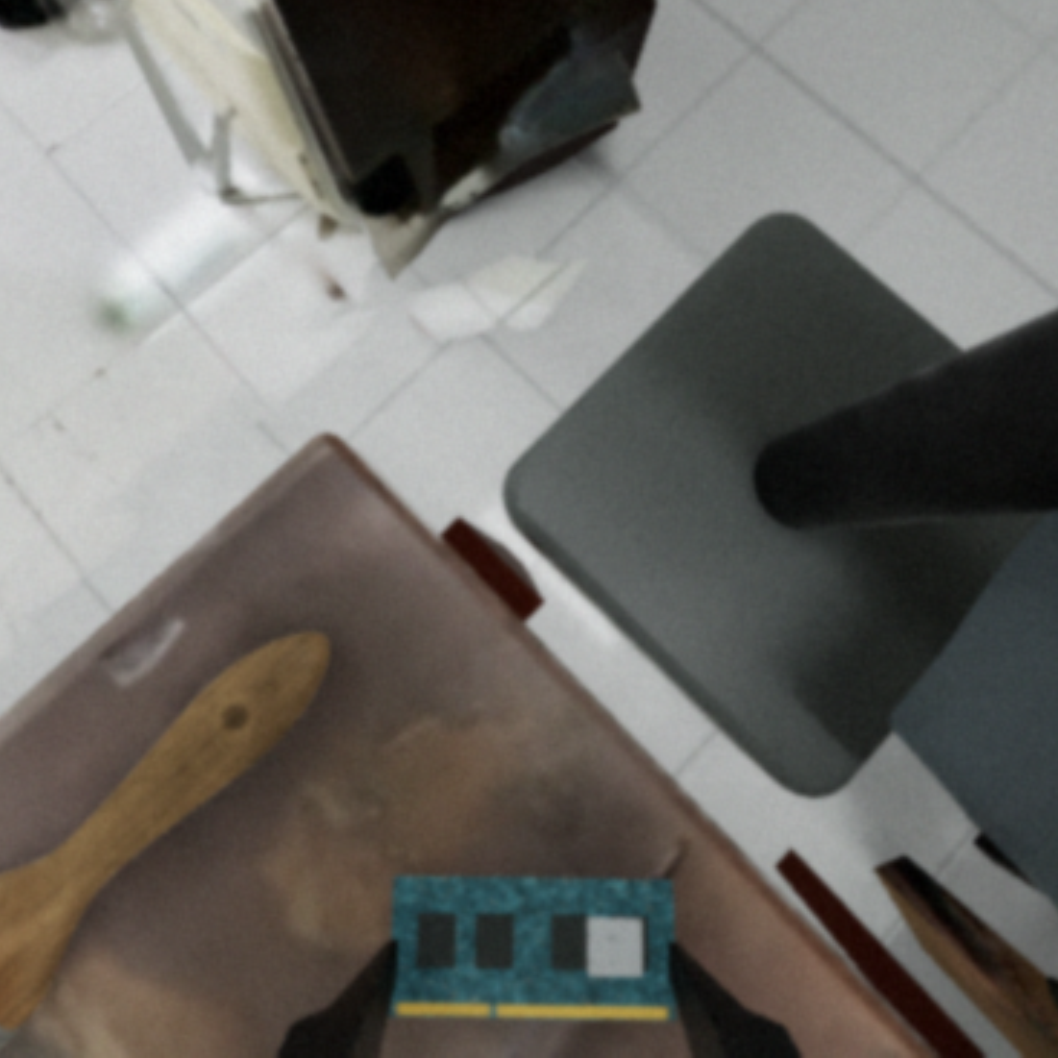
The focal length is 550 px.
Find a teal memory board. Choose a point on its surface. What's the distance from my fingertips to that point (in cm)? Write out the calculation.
Where the fingertips would meet: at (531, 944), depth ≈ 13.5 cm
Teal memory board: at (526, 938), depth ≈ 13.2 cm
Forward = object depth - fingertip depth = 13.2 - 13.5 = -0.3 cm
Right of the fingertips ≈ -0.2 cm
Down from the fingertips ≈ -0.5 cm
Total distance = √(forward² + right² + down²) = √((-0.3)² + (-0.2)² + (-0.5)²) = 0.6 cm
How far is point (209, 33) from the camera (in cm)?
68.3
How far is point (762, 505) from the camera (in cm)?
70.4
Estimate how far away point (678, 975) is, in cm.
12.3
